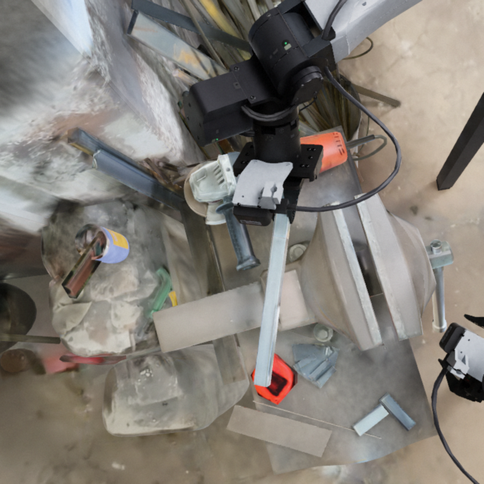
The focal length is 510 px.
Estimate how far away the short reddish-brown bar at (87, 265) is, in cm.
109.7
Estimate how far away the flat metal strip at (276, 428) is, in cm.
83.6
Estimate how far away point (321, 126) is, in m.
1.516
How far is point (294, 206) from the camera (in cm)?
57.7
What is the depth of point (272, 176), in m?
0.588
